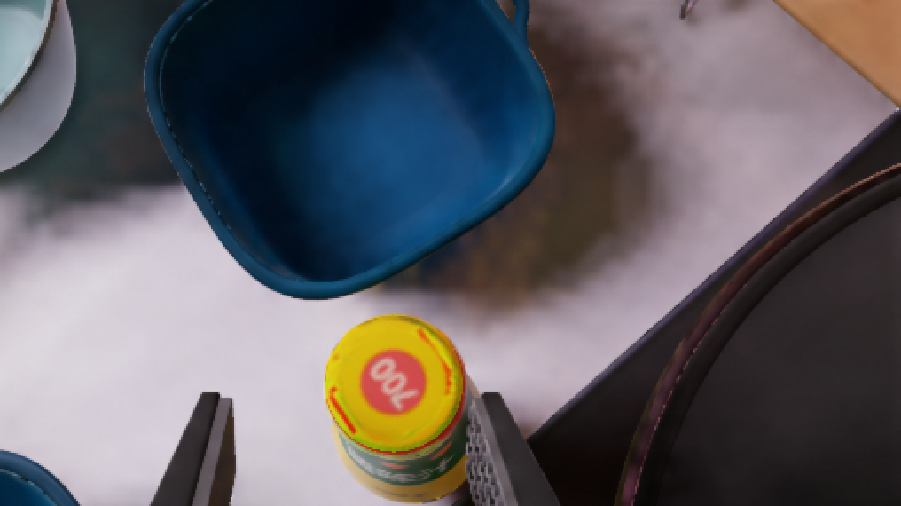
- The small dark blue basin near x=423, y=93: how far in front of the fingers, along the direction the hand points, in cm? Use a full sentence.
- In the pointing direction, the distance still to close between the jaws and the small dark blue basin near x=423, y=93 is 32.9 centimeters.
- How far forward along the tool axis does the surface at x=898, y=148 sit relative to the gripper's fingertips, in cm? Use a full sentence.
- The approach-axis offset between the TCP and the surface at x=898, y=148 is 27.6 centimeters.
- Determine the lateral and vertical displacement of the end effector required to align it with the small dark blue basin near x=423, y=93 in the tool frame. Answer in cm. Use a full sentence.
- To center the small dark blue basin near x=423, y=93 on the tool axis, the gripper moves 4.7 centimeters right and 3.2 centimeters up.
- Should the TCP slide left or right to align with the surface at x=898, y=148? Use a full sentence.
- Compared with the jaws, the surface at x=898, y=148 is off to the right.
